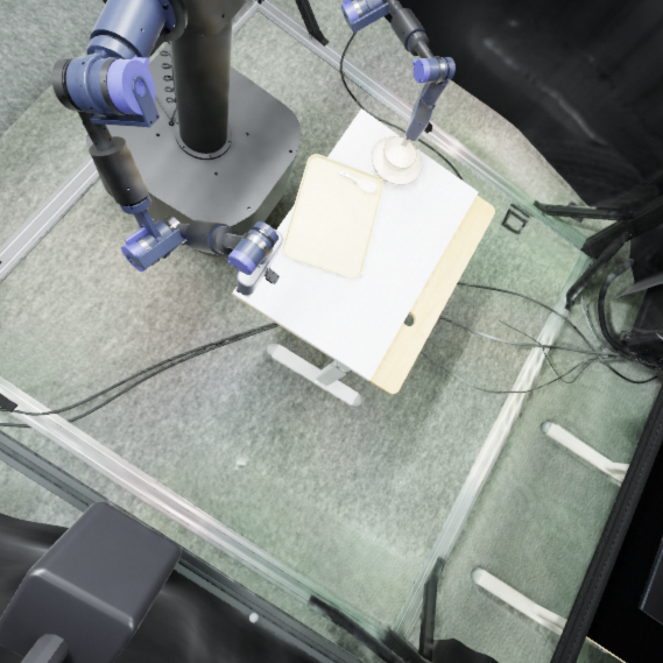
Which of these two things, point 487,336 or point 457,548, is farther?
point 487,336

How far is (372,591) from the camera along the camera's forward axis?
2120 millimetres

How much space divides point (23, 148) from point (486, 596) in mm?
2607

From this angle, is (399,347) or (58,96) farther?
(399,347)

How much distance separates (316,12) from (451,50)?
0.677m

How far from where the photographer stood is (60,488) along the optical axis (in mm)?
1101

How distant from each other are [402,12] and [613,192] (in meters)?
1.614

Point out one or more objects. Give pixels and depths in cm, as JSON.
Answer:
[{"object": "white bowl", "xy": [394, 159], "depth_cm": 184.4}, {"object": "beige tray", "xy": [337, 214], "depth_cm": 177.4}]

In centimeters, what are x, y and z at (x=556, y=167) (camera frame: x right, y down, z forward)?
(117.1, -85.1, 275.0)

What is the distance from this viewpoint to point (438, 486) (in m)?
2.271

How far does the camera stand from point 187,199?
1879mm

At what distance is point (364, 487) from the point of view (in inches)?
86.76

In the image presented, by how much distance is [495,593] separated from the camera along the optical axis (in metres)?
2.191

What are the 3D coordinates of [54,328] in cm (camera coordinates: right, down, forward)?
(-103.0, -0.9, 209.7)

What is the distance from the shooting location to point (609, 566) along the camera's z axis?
1350 mm

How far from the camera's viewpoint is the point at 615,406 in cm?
254.6

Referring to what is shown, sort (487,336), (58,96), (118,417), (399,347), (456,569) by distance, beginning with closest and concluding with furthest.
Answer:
(58,96)
(399,347)
(118,417)
(456,569)
(487,336)

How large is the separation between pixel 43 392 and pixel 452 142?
2.095m
